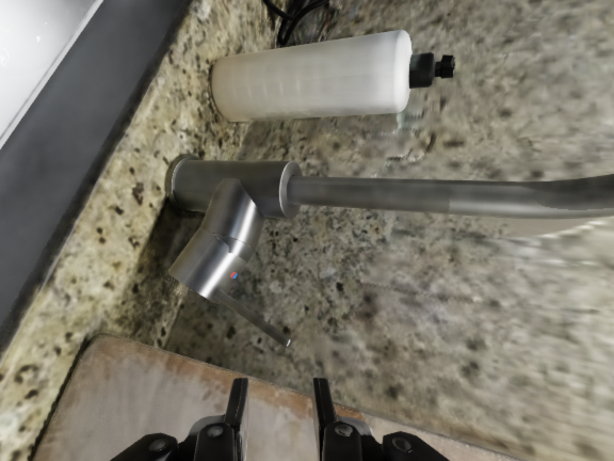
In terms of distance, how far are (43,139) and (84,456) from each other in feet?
0.775

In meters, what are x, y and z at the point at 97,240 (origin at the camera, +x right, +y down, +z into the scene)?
(-0.144, 0.007, 0.223)

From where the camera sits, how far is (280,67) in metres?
0.285

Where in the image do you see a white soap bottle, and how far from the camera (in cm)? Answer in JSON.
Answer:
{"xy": [381, 85], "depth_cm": 26.2}

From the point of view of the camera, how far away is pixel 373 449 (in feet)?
0.378

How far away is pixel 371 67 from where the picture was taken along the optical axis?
10.18 inches

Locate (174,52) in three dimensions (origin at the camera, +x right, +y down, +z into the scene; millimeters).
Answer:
(-110, -146, 272)

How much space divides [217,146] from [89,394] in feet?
0.768

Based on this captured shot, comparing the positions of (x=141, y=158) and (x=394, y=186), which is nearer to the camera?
(x=394, y=186)

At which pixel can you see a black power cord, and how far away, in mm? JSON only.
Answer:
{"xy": [311, 6], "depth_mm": 362}

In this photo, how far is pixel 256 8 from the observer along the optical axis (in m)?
0.379

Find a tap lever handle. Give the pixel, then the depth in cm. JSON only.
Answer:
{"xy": [212, 256], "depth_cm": 23.7}

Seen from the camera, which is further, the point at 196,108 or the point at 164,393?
the point at 196,108

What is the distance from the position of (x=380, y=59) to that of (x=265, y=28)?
21.2 cm

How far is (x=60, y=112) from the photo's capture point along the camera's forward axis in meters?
0.275

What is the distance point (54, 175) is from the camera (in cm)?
23.5

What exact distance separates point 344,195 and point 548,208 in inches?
4.54

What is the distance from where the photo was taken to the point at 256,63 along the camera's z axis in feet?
0.968

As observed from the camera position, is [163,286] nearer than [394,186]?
No

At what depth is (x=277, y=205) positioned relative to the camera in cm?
24.9
